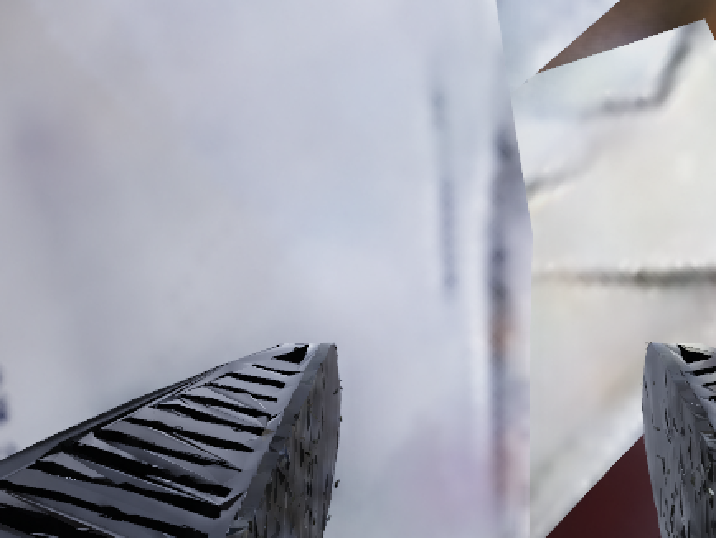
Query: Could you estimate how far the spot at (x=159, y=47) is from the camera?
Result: 0.158 m
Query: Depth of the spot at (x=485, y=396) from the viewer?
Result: 0.160 m
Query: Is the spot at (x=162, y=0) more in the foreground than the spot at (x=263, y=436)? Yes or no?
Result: No
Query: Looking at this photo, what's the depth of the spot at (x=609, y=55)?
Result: 0.202 m
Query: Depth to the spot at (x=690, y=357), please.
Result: 0.119 m
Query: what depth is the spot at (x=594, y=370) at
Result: 0.204 m
